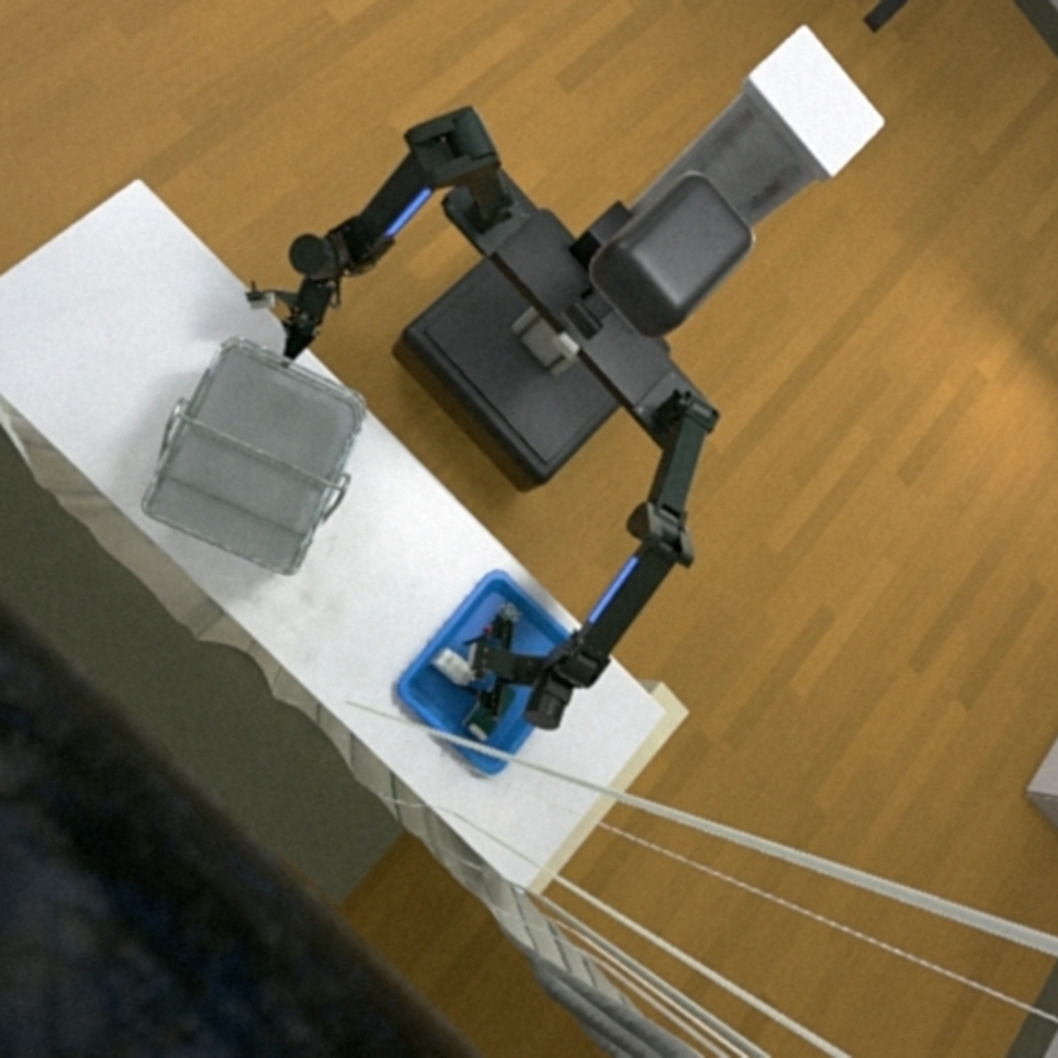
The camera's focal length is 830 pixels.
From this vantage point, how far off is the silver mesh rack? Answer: 1.32 metres
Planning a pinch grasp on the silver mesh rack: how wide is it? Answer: 0.28 metres
